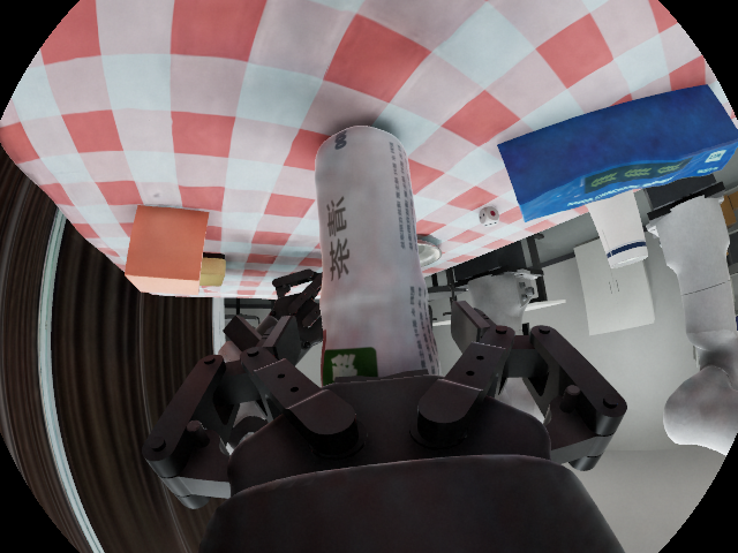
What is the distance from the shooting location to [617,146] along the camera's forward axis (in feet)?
0.369

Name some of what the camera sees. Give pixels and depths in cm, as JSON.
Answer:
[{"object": "blue cracker box", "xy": [648, 145], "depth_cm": 9.6}, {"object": "orange block", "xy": [166, 234], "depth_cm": 19.9}, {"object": "white bottle", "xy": [377, 277], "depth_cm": 12.3}]

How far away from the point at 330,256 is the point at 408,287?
0.137ft

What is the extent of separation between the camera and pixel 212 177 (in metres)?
0.179

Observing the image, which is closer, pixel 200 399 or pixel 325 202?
pixel 200 399

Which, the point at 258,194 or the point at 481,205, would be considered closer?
the point at 258,194

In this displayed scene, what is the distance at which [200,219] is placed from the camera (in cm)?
22.0

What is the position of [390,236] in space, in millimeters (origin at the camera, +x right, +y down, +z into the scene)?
(10, -19, 131)

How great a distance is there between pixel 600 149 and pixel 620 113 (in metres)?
0.038

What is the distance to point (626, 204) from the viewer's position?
0.201 m

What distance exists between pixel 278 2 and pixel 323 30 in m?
0.025

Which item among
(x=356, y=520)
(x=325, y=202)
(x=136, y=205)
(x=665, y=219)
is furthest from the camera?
(x=665, y=219)

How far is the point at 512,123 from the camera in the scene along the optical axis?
0.148 meters

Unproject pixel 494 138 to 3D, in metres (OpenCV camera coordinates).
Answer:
(0.089, -0.098, 0.166)

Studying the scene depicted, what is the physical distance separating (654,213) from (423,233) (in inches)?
16.24

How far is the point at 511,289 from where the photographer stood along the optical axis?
22.99 inches

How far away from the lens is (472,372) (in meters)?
0.072

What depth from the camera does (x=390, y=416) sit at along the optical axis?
0.066 meters
